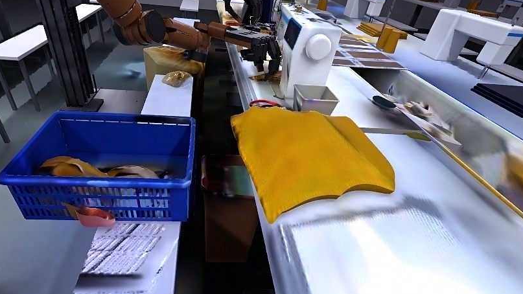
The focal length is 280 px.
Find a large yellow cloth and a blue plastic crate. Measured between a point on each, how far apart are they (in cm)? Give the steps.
Large yellow cloth: at (292, 155), depth ~ 68.7 cm
Blue plastic crate: at (174, 173), depth ~ 112.8 cm
Gap in the image plane ~ 36.4 cm
Depth gap = 112.8 - 68.7 = 44.1 cm
Straight-line distance = sqrt(gap in the image plane**2 + depth gap**2) = sqrt(36.4**2 + 44.1**2) = 57.2 cm
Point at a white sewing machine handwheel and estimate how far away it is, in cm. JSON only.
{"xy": [319, 45], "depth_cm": 87.2}
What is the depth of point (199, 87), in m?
2.145
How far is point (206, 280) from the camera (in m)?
1.284
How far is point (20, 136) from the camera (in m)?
2.030
